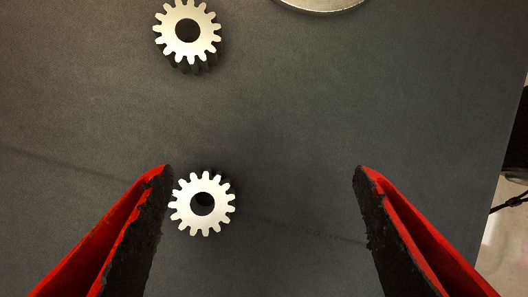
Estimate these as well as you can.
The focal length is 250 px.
1. gripper to the silver gear at pixel (x=190, y=211): go left or go right?
a. left b. right
a. left
2. Gripper needs to go left or right to reach the surface at (x=221, y=214)?
a. right b. left
b. left
3. What's the fingertip-to-target distance if the target is the surface at (x=166, y=56)?
a. 0.060 m b. 0.180 m c. 0.104 m
c. 0.104 m
4. Is the gripper going to be short of the surface at (x=221, y=214) even after moving 0.01 m in the direction it points?
a. Yes b. No
a. Yes
